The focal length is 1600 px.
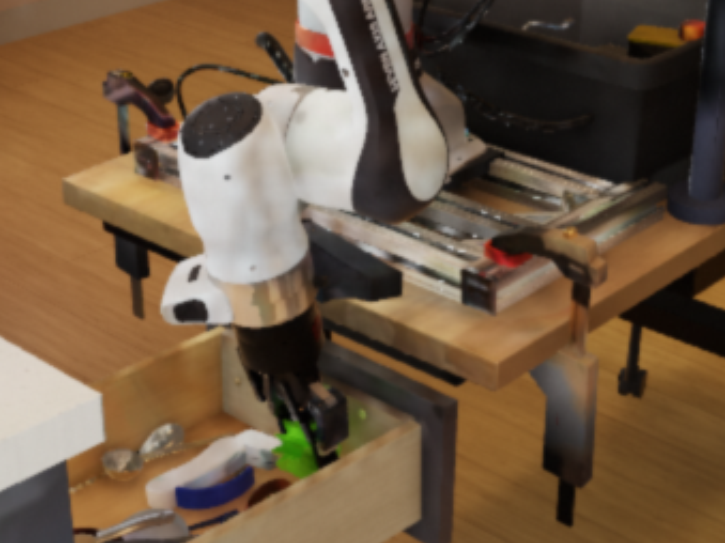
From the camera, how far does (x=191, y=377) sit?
5.053ft

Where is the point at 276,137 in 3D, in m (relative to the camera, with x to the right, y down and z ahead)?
(-0.067, -0.104, 1.258)

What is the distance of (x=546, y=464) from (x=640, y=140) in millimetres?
340

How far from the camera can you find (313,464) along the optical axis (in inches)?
55.97

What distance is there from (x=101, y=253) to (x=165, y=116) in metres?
1.62

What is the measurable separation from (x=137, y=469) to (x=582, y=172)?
1.834 ft

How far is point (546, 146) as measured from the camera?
169.0 cm

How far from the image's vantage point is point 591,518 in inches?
97.55

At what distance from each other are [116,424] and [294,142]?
1.167ft

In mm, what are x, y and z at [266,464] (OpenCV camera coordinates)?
(-90, 181, 1489)

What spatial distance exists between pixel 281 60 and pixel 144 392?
480mm

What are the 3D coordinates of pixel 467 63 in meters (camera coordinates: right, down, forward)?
(0.111, -0.221, 1.722)

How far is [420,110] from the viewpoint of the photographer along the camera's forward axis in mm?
1269

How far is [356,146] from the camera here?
49.65 inches

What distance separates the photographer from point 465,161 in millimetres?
1666

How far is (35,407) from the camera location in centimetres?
99.1

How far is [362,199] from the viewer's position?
4.178 feet

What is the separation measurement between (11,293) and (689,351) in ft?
4.33
